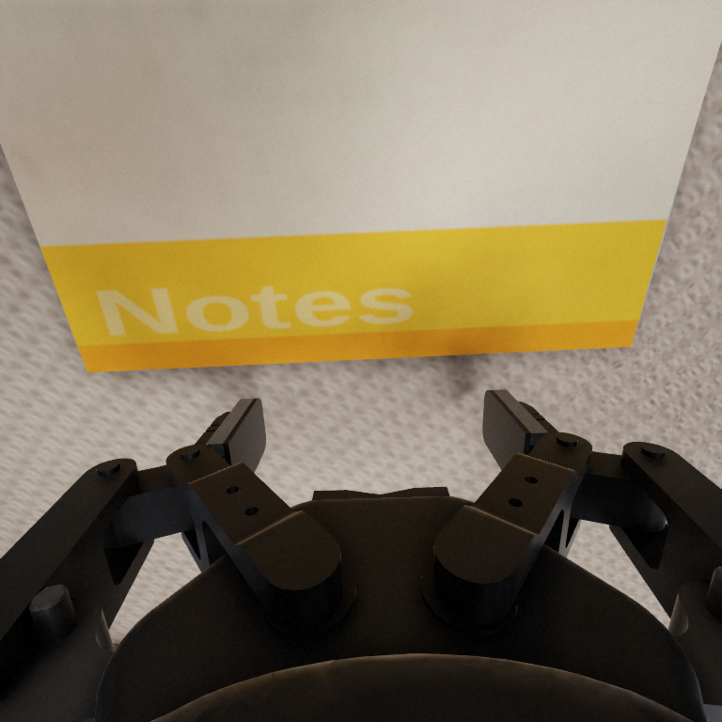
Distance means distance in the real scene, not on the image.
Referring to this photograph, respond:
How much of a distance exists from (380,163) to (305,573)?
4.50 inches

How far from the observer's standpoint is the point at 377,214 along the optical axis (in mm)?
127

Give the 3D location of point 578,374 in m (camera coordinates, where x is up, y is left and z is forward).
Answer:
(-0.006, -0.093, 0.164)

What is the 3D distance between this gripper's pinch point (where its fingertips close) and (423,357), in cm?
3.0

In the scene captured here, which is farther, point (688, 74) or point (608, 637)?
point (688, 74)

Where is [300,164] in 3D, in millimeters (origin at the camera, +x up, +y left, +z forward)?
(61, 19, 120)

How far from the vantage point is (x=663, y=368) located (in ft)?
0.539

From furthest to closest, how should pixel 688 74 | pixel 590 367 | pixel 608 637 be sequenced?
pixel 590 367, pixel 688 74, pixel 608 637

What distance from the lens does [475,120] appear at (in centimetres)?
11.6

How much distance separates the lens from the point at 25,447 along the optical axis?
171mm

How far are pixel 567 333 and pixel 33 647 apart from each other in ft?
0.547

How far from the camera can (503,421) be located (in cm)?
12.7

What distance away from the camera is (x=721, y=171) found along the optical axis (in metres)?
0.132

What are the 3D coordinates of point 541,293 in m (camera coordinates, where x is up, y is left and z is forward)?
(0.025, -0.066, 0.140)

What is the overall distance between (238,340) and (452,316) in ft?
0.265

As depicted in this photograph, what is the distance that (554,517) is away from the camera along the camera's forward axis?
72 millimetres

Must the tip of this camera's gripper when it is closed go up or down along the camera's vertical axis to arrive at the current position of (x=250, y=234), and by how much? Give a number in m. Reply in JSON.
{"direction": "up", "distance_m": 0.062}

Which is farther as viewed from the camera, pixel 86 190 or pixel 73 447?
pixel 73 447

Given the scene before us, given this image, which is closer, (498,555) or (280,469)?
(498,555)

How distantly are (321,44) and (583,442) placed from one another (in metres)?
0.131

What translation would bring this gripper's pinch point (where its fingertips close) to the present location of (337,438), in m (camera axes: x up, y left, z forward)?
(-0.015, 0.016, 0.020)

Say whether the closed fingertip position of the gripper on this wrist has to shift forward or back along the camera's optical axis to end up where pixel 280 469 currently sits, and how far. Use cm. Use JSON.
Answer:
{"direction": "forward", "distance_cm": 2.7}

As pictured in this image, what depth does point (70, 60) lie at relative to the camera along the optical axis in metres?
0.107

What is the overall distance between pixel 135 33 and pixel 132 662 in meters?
0.144

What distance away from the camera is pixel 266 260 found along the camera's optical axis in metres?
0.132

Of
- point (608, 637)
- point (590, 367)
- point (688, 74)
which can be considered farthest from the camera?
point (590, 367)

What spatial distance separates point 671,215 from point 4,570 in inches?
8.20
